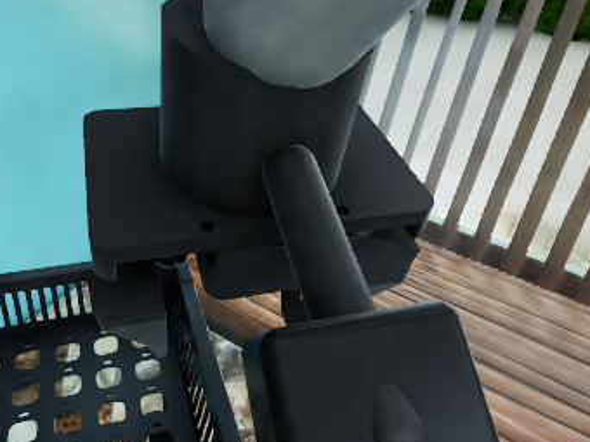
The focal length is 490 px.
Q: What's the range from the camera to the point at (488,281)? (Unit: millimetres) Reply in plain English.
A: Depth: 878 millimeters.
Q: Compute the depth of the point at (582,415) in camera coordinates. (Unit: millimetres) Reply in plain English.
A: Somewhere near 689 millimeters.
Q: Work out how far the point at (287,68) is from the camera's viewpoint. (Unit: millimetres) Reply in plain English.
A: 103 millimeters, roughly.
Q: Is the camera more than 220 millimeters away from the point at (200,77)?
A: no
